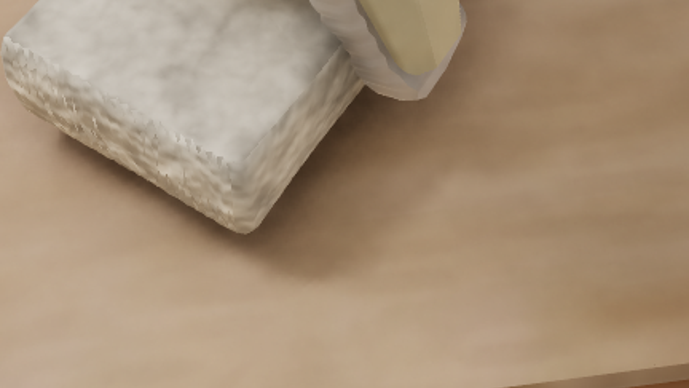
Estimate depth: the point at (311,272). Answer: 0.269 metres
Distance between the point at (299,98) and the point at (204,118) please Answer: 0.020 metres
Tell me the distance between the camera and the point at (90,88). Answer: 0.249 metres
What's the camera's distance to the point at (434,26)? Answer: 0.254 metres
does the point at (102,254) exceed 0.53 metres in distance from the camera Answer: Nope
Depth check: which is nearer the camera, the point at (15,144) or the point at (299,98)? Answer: The point at (299,98)
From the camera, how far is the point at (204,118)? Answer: 0.245 metres
